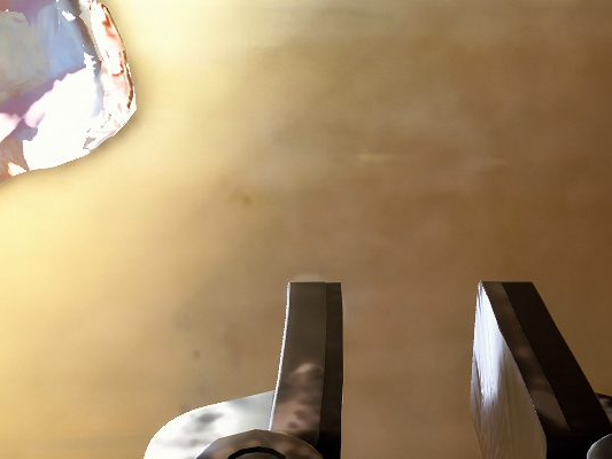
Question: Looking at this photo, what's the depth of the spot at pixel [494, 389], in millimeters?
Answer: 104

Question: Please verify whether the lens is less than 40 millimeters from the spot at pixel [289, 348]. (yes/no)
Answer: No.

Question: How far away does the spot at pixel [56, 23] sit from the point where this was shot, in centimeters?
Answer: 23.2

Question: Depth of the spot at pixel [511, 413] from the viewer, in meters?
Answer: 0.095

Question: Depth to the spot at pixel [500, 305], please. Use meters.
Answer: 0.105

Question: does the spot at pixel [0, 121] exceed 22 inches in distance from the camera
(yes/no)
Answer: No.

